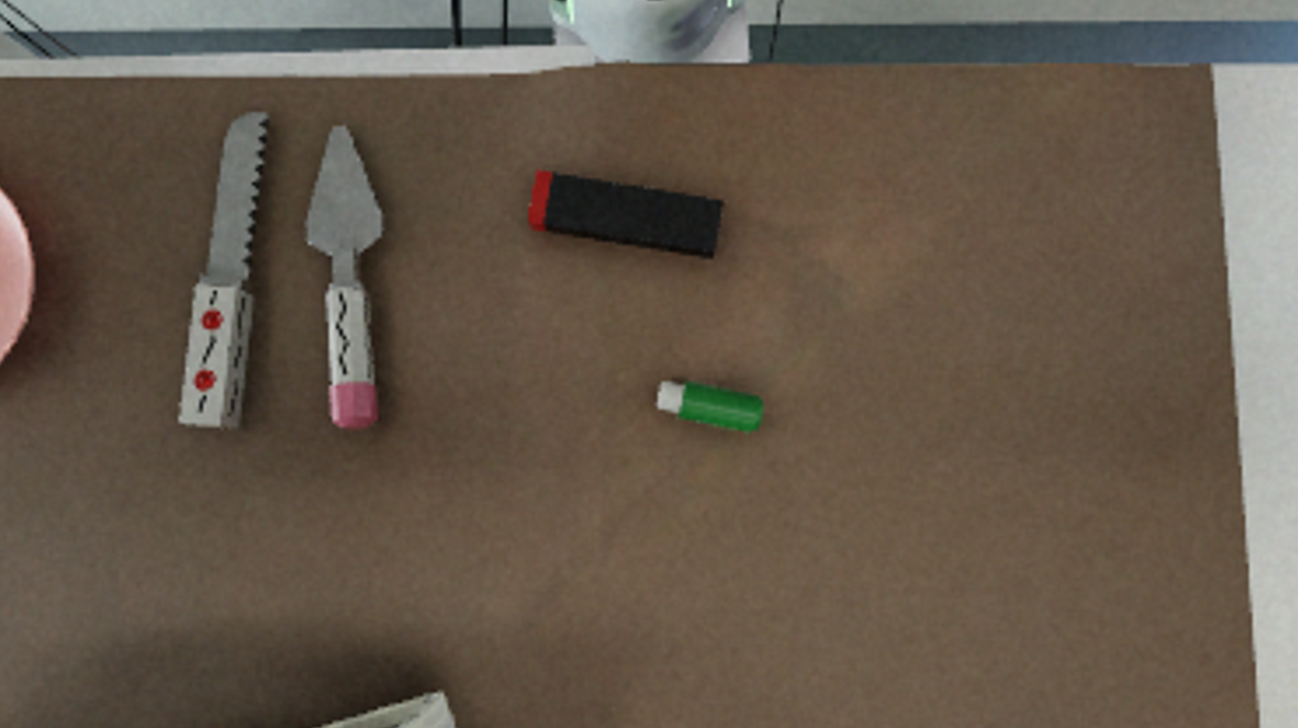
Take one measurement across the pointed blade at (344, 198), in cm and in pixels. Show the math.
True size ≈ 12.7 cm
Edge pixels: (344, 126), (344, 287)
Apparent size = 287 - 126 = 161 px
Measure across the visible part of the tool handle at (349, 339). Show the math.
True size ≈ 6.8 cm
Edge pixels: (347, 287), (352, 380)
Apparent size = sqrt((352 - 347)^2 + (380 - 287)^2) = 93 px
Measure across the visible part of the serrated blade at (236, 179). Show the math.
True size ≈ 13.6 cm
Edge pixels: (225, 286), (243, 115)
Apparent size = sqrt((243 - 225)^2 + (286 - 115)^2) = 172 px
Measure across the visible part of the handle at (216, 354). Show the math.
True size ≈ 10.2 cm
Edge pixels: (208, 426), (225, 287)
Apparent size = sqrt((225 - 208)^2 + (426 - 287)^2) = 140 px
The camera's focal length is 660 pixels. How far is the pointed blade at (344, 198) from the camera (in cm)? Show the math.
Depth = focal length * true size / apparent size = 660 * 12.7 / 161 = 52.1 cm
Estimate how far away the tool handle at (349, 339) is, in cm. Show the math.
Depth = focal length * true size / apparent size = 660 * 6.8 / 93 = 48.3 cm
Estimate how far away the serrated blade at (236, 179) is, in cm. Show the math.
Depth = focal length * true size / apparent size = 660 * 13.6 / 172 = 52.2 cm
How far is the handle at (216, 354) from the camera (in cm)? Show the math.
Depth = focal length * true size / apparent size = 660 * 10.2 / 140 = 48.1 cm
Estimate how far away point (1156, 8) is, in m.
1.268
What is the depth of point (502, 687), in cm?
47.6
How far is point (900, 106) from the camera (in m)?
0.501
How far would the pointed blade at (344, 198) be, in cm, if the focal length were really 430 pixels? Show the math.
Depth = focal length * true size / apparent size = 430 * 12.7 / 161 = 33.9 cm
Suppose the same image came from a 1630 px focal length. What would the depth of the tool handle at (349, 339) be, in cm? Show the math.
Depth = focal length * true size / apparent size = 1630 * 6.8 / 93 = 119.2 cm
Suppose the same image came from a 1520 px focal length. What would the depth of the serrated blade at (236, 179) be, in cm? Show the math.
Depth = focal length * true size / apparent size = 1520 * 13.6 / 172 = 120.2 cm
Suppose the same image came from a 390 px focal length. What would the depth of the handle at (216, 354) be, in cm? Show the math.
Depth = focal length * true size / apparent size = 390 * 10.2 / 140 = 28.4 cm
